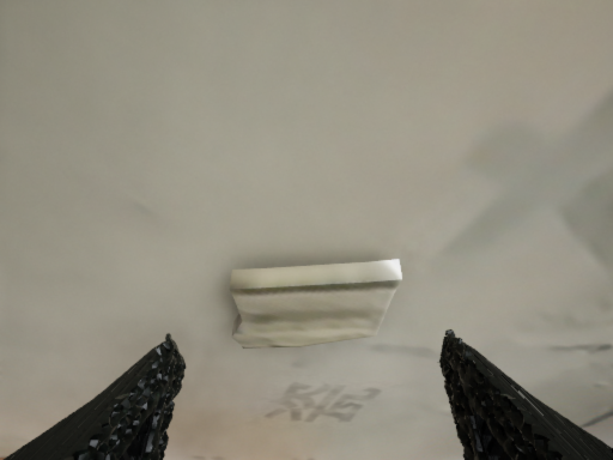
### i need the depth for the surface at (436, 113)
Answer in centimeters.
~8.0 centimeters.

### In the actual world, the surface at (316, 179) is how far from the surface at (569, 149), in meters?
~0.062 meters.

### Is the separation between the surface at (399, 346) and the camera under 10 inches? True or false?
True.

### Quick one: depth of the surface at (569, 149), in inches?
~3.4 inches.

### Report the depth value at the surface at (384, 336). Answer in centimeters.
~18.7 centimeters.

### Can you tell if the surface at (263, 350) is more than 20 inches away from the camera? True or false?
False.

